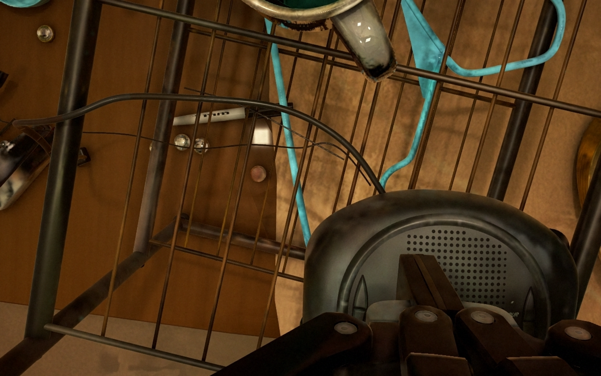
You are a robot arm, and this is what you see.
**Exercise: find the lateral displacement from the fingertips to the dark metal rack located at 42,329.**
7.2 inches left

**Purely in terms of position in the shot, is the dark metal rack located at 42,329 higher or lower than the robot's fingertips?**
lower

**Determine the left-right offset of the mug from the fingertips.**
0.6 inches left

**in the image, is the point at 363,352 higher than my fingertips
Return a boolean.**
false

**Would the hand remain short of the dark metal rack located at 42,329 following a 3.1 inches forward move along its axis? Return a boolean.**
true

